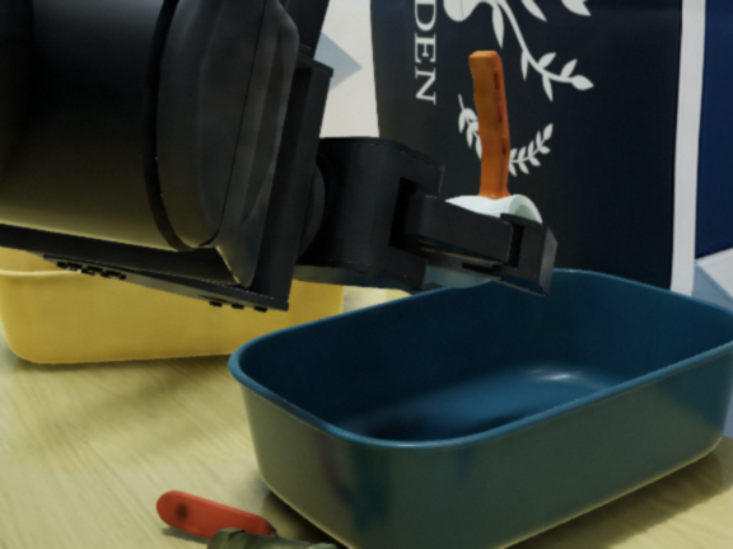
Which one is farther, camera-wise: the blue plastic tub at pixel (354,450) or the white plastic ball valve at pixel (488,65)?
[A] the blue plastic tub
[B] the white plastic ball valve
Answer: [B]
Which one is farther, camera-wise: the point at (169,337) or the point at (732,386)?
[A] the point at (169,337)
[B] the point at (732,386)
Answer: [A]
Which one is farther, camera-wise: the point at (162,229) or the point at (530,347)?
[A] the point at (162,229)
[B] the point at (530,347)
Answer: [B]
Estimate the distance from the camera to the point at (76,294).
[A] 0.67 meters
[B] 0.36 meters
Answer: [A]
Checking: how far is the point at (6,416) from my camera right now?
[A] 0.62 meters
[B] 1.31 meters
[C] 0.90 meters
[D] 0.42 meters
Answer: [A]
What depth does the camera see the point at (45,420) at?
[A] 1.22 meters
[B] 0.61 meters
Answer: [B]
